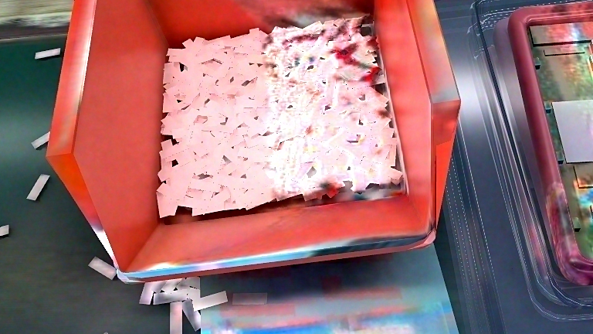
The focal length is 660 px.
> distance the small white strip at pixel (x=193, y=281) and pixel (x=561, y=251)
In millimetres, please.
142 mm
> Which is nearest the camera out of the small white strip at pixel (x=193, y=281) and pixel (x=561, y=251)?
pixel (x=561, y=251)
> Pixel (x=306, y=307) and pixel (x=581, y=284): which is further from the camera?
pixel (x=306, y=307)
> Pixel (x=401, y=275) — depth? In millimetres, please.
261 mm
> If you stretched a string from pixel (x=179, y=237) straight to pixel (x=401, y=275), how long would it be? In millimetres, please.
90 mm
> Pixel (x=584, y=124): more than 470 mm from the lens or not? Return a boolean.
false
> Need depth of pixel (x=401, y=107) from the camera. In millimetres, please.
268 mm
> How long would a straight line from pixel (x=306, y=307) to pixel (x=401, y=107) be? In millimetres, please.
88 mm
